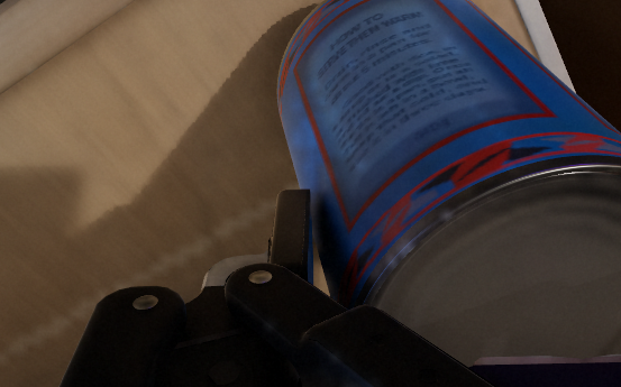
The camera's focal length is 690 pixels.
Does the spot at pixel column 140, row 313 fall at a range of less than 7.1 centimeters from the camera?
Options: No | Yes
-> No
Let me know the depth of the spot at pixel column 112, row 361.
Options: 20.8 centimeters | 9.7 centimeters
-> 9.7 centimeters
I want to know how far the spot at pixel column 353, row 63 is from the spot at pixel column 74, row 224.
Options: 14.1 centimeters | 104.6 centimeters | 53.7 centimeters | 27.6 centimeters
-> 14.1 centimeters
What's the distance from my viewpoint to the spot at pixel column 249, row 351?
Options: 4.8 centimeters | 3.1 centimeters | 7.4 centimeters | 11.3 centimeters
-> 11.3 centimeters
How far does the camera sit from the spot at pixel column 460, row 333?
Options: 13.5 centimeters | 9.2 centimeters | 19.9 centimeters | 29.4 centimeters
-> 13.5 centimeters
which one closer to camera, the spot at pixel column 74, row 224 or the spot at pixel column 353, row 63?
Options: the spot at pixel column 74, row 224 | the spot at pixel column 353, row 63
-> the spot at pixel column 353, row 63
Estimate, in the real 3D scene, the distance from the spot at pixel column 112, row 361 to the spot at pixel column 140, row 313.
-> 1.2 centimeters
